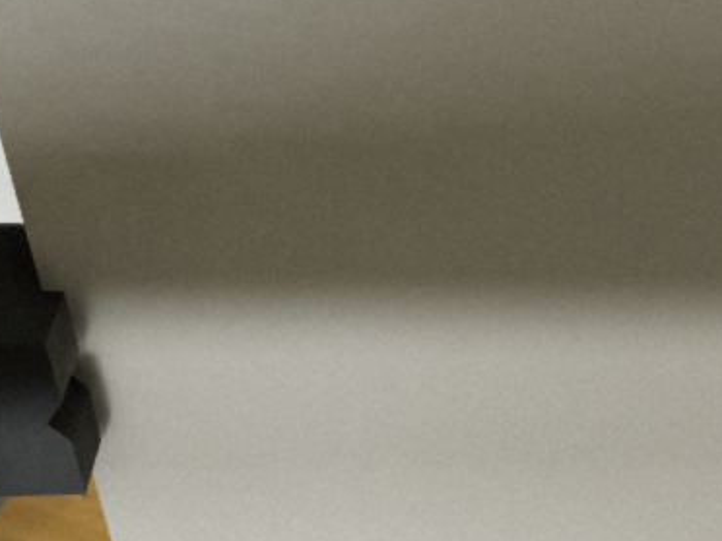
deeper of pixel column 171, row 532 and pixel column 243, row 251: pixel column 171, row 532
larger camera distance pixel column 426, row 53 or pixel column 82, row 431: pixel column 82, row 431
depth to pixel column 76, row 262: 0.098 m
distance from camera to pixel column 713, row 161: 0.089 m
